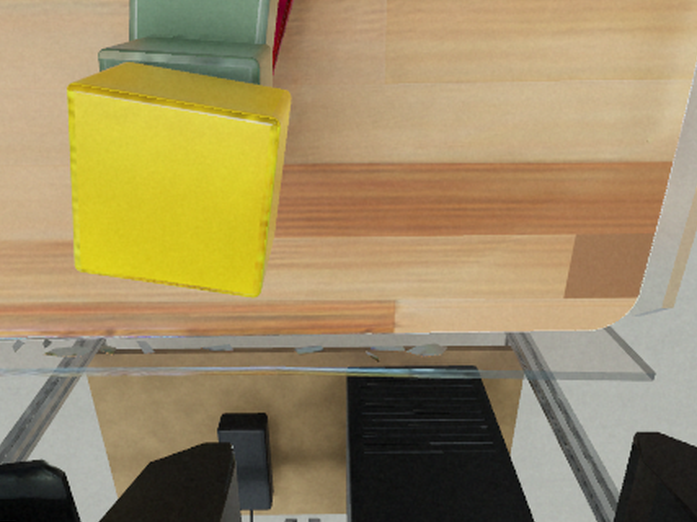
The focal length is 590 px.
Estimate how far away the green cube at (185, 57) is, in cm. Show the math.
Actual span ≈ 3.2 cm
Edge pixels: (99, 51), (272, 65)
Apparent span = sqrt((272 - 99)^2 + (65 - 51)^2) = 174 px
Depth = focal length * actual span / apparent span = 590 * 3.2 / 174 = 10.9 cm
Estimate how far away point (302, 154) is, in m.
0.229
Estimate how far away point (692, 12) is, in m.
0.206
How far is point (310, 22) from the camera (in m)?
0.207
